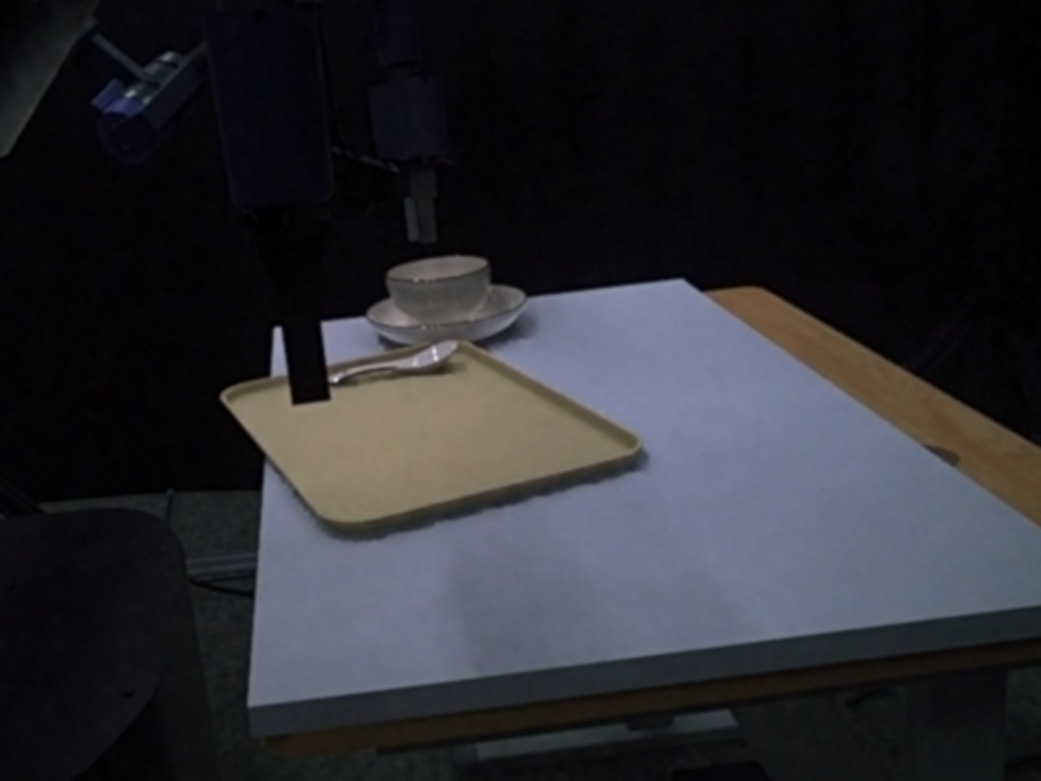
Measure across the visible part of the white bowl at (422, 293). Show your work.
Actual span ~ 10.7 cm
Edges: (391, 296), (489, 286)
Span in the image = sqrt((489 - 391)**2 + (296 - 286)**2) = 99 px
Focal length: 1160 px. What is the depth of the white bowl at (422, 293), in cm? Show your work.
Distance from the camera = focal length * actual span / span in the image = 1160 * 10.7 / 99 = 125.4 cm
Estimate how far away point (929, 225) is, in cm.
233.6
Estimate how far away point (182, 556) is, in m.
1.25
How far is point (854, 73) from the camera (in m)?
2.20
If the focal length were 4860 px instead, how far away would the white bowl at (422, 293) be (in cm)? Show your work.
Distance from the camera = focal length * actual span / span in the image = 4860 * 10.7 / 99 = 525.3 cm
